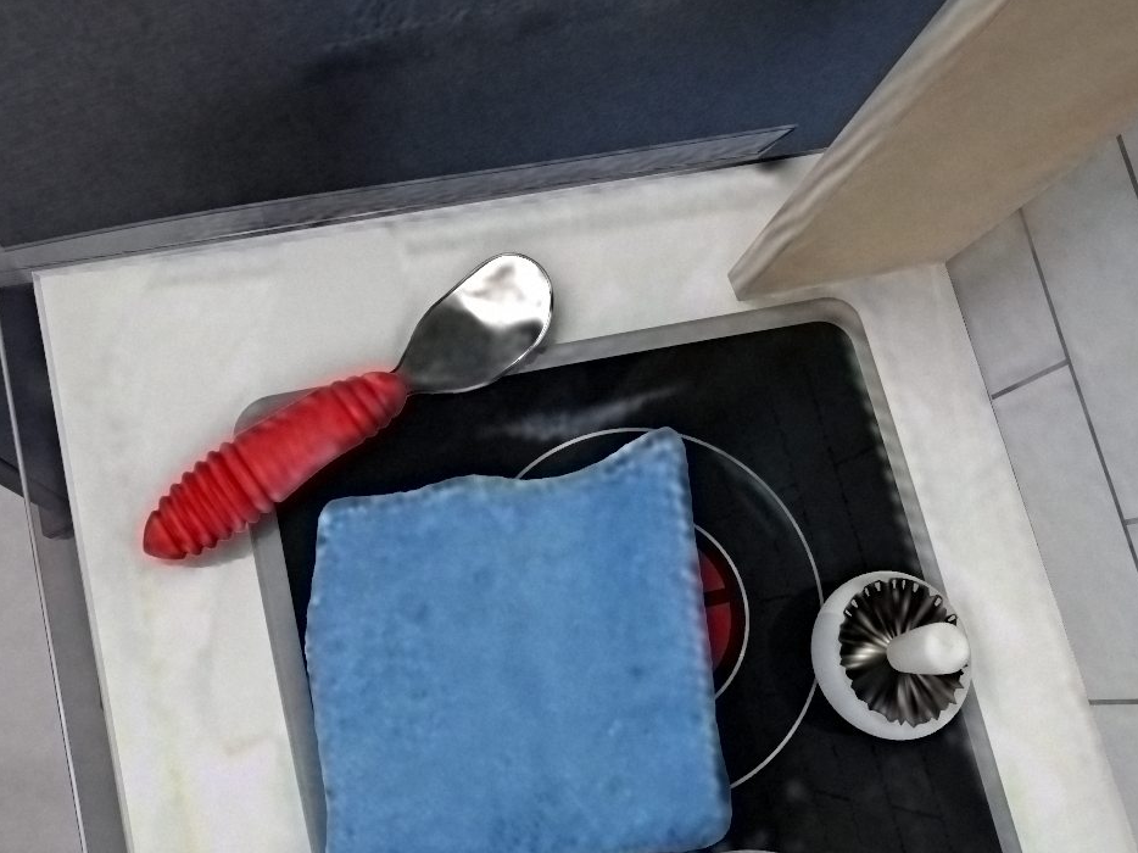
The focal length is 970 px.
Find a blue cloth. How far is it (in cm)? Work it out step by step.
Location: (565, 664)
Edges: (310, 690), (709, 637)
Apparent size = sqrt((709 - 310)^2 + (690 - 637)^2) = 403 px
True size: about 11.1 cm
Distance from the camera = focal length * true size / apparent size = 970 * 11.1 / 403 = 26.7 cm
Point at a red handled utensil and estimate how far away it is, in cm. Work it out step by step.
Location: (503, 294)
Edges: (150, 555), (550, 279)
Apparent size = sqrt((550 - 150)^2 + (555 - 279)^2) = 486 px
True size: about 13.7 cm
Distance from the camera = focal length * true size / apparent size = 970 * 13.7 / 486 = 27.3 cm
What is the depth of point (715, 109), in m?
0.618
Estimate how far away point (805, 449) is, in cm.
29.4
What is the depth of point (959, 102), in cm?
20.9
